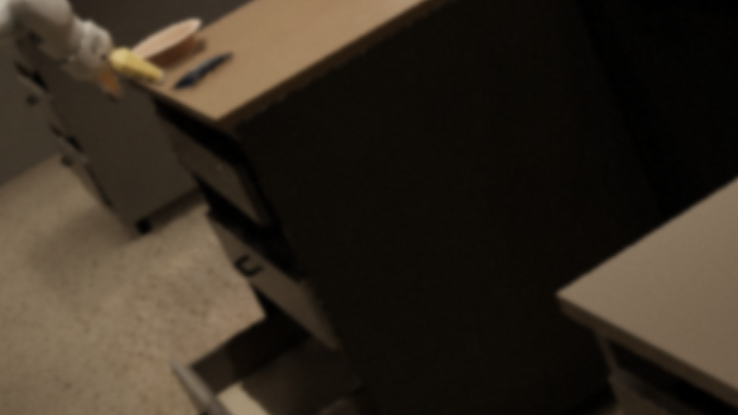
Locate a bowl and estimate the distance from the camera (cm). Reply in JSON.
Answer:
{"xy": [178, 41], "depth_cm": 284.7}

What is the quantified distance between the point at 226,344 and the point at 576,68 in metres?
0.971

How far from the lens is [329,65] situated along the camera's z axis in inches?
97.46

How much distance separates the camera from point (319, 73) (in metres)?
2.472

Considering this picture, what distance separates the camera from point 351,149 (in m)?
2.518

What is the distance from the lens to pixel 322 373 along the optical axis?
3.025m

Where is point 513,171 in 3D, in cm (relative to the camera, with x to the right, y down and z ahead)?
(25.4, -6.3, 264.4)

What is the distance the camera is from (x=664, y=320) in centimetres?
129.1

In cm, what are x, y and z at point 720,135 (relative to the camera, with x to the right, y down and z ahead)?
(57.3, -11.7, 248.2)

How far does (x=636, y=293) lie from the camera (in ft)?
4.435

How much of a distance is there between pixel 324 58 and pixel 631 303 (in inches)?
47.86

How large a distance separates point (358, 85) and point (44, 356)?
2.159 m

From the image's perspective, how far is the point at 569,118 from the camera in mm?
2664

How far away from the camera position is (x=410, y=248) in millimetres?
2599

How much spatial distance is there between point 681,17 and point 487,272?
1.871ft
